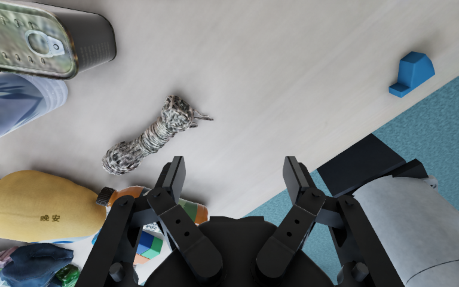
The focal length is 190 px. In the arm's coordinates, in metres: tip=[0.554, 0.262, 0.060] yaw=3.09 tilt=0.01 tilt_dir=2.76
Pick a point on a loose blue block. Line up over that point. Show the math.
Loose blue block: at (412, 64)
Going straight down, the gripper lands at: (231, 103)
Offset right in the image ≈ 0.218 m
Offset up in the image ≈ 0.058 m
Image right, in the arm's axes = (cos(yaw), sin(yaw)) = (cos(3.09), sin(3.09)) = (-0.999, 0.052)
Image up, in the arm's axes = (-sin(yaw), cos(yaw)) = (-0.052, -0.999)
Move = offset right · image right + offset up · image up = 0.218 · (-0.999, 0.052) + 0.058 · (-0.052, -0.999) = (-0.221, -0.047) m
New position = tip + move = (0.554, 0.262) + (-0.221, -0.047) = (0.333, 0.215) m
Length of the move = √((-0.221)² + (-0.047)²) = 0.226 m
Already lined up (within 0.02 m)? 0.226 ≥ 0.02, so no
